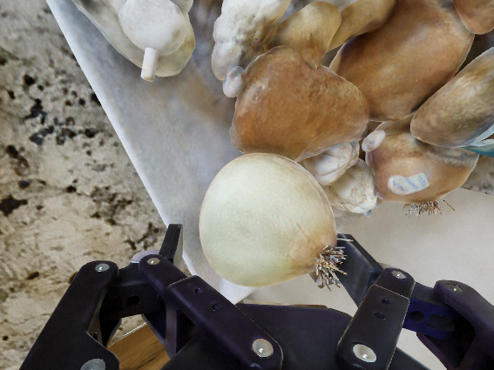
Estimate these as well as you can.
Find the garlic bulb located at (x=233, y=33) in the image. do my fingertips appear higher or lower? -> lower
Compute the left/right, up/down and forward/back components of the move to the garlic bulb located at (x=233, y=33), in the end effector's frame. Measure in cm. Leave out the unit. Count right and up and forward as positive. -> -1.5, +10.9, +1.5
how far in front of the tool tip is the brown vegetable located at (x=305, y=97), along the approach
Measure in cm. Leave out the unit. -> 1.8
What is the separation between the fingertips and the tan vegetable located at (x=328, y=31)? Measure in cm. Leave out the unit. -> 12.3
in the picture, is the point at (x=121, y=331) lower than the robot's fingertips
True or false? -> true
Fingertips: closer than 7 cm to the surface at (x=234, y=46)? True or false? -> false
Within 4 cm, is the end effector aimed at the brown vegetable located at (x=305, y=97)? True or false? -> false
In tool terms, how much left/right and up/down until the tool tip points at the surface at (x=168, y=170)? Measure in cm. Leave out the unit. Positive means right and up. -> -5.6, +3.3
